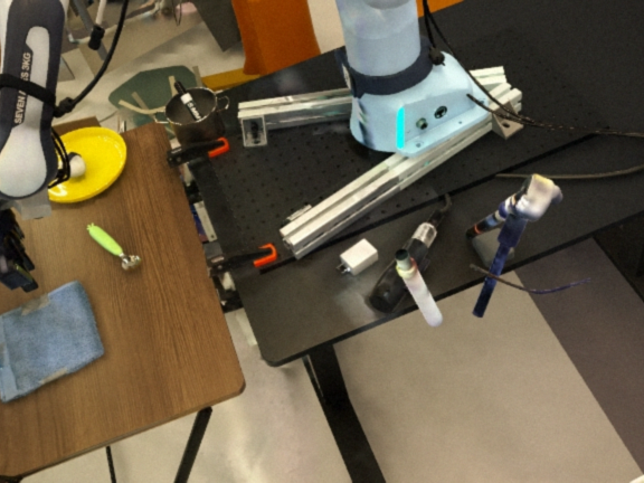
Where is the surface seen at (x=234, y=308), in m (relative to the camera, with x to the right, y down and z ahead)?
(-0.142, 0.107, 1.283)

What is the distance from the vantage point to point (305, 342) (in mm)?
1135

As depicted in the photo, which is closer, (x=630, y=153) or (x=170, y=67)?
(x=630, y=153)

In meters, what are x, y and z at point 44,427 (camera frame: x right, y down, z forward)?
(-0.405, 0.272, 1.156)

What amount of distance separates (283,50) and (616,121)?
1.231 metres

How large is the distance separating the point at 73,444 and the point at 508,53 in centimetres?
97.5

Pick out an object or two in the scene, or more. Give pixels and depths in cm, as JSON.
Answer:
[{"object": "green handled spoon", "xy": [104, 239], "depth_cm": 134.0}, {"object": "blue towel", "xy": [29, 349], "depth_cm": 123.8}, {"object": "white charger", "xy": [359, 257], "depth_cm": 118.4}]

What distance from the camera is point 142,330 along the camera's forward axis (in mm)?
1235

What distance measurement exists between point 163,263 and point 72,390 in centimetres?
25.2

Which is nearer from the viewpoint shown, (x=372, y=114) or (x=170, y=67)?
(x=372, y=114)

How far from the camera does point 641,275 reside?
6.283ft

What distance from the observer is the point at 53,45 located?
892mm

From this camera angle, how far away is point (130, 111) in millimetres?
2639

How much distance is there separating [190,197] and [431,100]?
49.0 cm

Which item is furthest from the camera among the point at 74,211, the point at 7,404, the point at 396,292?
the point at 74,211

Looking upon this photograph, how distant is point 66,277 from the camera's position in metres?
1.325

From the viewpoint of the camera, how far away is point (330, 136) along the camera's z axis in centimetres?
136.6

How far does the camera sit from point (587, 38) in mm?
1433
